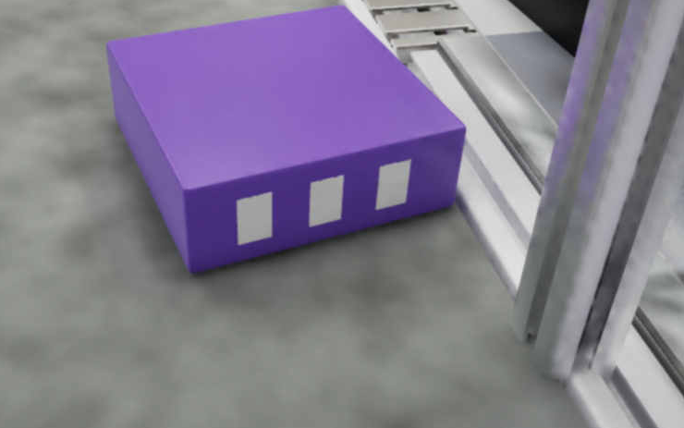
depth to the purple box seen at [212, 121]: 13.7 in
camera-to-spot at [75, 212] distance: 14.4 in
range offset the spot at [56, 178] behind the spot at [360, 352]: 2.7 in
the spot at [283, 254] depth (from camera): 13.8 in
